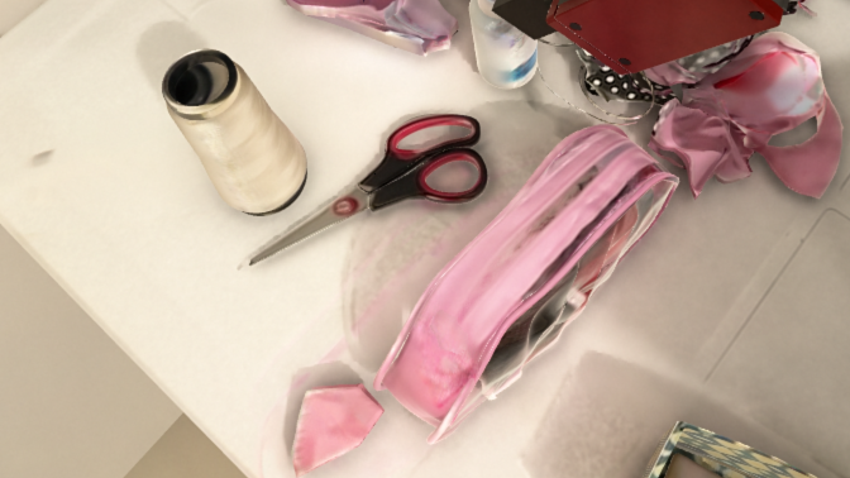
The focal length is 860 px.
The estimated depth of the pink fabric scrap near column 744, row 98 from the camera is 20.3 inches.
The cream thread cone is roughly 1.7 inches across.
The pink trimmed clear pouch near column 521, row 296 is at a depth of 15.3 inches.
